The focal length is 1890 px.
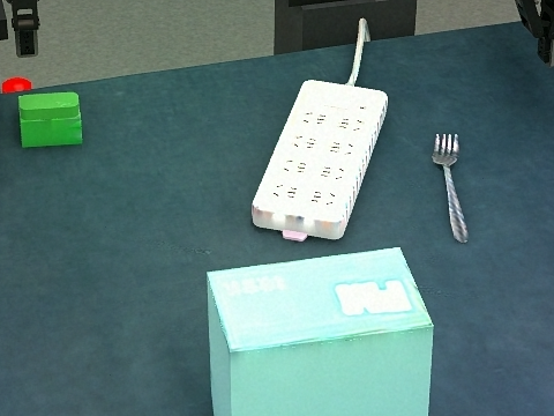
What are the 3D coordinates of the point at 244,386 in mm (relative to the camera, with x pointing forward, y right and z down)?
(1537, -27, 145)

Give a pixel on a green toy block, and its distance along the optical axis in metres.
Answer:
(54, 127), 1.989 metres

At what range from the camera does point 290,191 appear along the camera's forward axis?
1905mm

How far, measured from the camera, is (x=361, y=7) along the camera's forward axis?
2.24m

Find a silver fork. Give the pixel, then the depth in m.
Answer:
(458, 231), 1.896 m

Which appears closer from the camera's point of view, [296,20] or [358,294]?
[358,294]

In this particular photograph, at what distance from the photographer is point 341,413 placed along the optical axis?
1.58 m

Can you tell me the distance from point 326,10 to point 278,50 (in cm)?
17.2

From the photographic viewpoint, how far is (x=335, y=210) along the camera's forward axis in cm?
188.1

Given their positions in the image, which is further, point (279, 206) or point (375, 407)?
point (279, 206)

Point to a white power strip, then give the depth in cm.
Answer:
(320,155), 195.2 cm

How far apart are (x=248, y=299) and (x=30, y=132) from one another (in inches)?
20.20

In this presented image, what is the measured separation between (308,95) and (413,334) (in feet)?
1.80

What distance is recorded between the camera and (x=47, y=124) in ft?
6.51

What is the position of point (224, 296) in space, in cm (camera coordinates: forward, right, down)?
(156.3, -4.3, 7.3)

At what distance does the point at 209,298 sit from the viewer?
1.59 metres

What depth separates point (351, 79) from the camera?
6.833ft

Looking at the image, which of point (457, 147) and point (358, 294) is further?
point (457, 147)

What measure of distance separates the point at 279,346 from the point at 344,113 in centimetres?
54.0

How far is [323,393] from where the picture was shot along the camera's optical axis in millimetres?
1560
